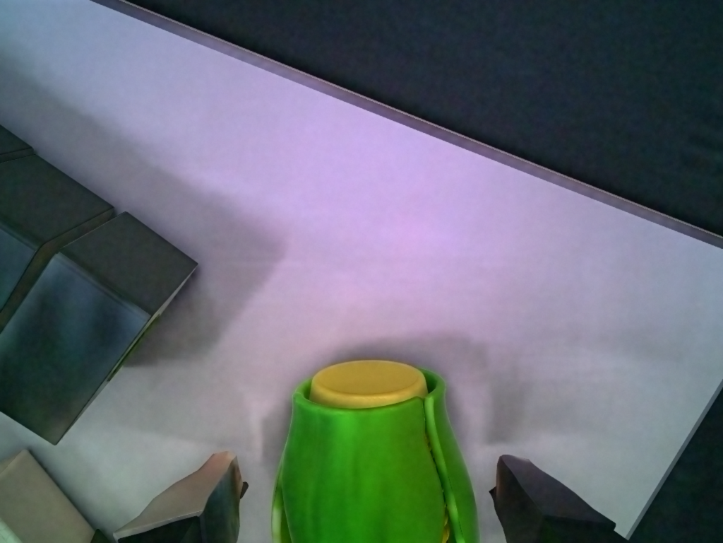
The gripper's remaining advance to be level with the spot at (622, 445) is 10 mm.
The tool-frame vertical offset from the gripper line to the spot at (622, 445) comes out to 1 mm up.
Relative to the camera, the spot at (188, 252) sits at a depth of 155 mm.
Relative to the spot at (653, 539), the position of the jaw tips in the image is higher.
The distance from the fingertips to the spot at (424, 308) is 44 mm.
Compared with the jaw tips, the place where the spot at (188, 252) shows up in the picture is higher.
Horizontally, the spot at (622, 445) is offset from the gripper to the right.
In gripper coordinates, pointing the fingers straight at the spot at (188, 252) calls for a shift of 44 mm to the left and 54 mm up.
